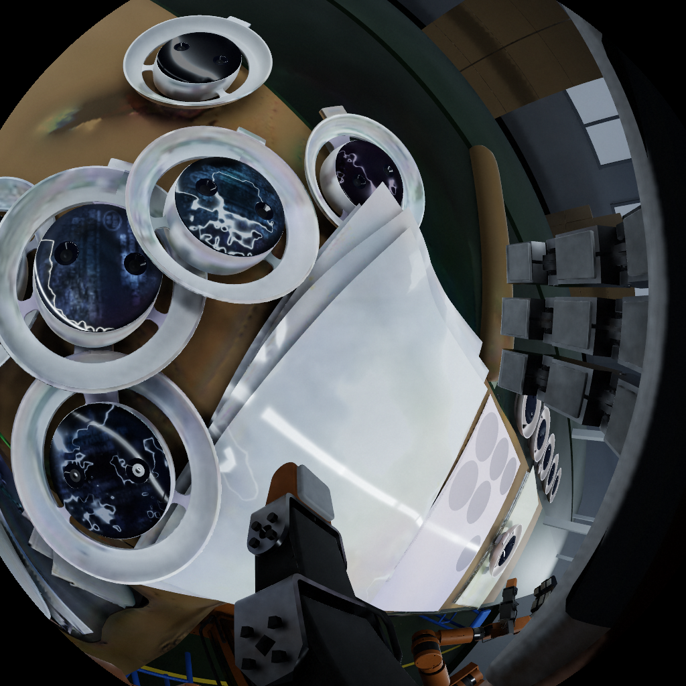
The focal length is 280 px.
Q: distance the spot at column 264, row 579 and the label sheet seen at column 437, row 550
A: About 40.1 centimetres, straight-line.
Q: Give me the range from the camera to the label sheet seen at column 437, row 550.
A: It's roughly 33.0 centimetres from the lens.
Q: Distance of the spot at column 437, row 94 from the lens?
A: I'd estimate 41.8 centimetres.
